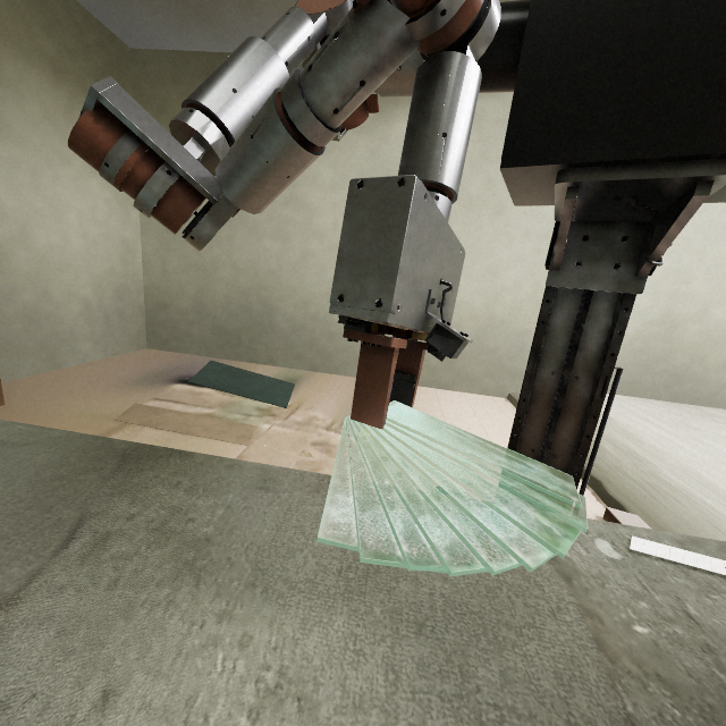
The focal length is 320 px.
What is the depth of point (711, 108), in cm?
30.2
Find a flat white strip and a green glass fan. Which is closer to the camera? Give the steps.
Flat white strip: at (638, 541), depth: about 26.8 cm
Green glass fan: at (521, 515), depth: about 17.7 cm
Comparison: 17.7 < 26.8
Closer to the camera: green glass fan
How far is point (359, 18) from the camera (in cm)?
21.3
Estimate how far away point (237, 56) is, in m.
0.370
